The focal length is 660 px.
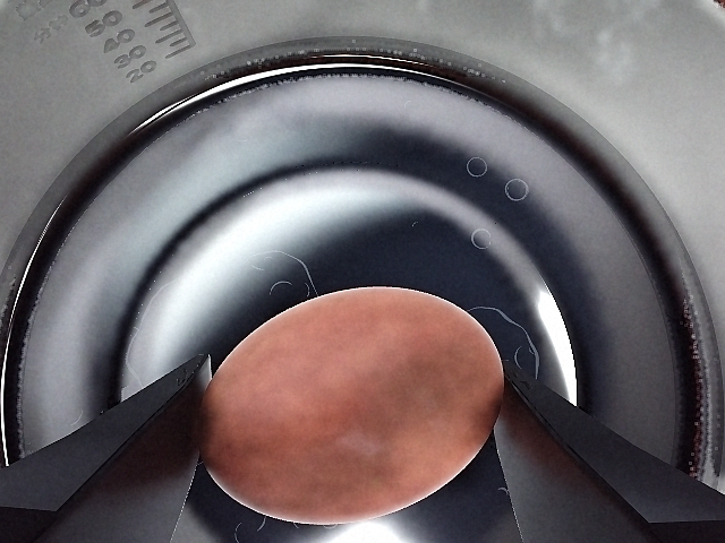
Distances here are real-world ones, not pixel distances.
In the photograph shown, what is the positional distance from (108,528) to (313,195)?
0.116 m

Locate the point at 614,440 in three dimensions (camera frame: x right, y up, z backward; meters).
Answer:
(0.037, -0.025, -0.100)

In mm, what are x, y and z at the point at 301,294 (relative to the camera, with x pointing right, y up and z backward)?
(-17, -6, -184)

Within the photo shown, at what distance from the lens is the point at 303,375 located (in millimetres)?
107

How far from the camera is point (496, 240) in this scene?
18.8 centimetres

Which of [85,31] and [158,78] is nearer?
[85,31]

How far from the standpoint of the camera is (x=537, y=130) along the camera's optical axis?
0.191 m

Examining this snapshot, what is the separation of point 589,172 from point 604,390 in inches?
2.42

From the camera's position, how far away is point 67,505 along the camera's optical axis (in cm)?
7.9

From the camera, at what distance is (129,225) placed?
0.185 meters

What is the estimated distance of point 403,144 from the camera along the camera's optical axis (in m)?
0.190

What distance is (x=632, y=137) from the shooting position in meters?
0.171

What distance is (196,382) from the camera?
0.120 meters

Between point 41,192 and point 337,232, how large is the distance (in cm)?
7.9

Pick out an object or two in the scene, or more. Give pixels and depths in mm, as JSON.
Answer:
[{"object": "brown egg", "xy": [299, 407], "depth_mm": 106}]

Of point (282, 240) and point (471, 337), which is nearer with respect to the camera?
point (471, 337)

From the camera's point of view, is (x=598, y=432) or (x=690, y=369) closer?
(x=598, y=432)

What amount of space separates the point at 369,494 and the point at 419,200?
0.325 feet
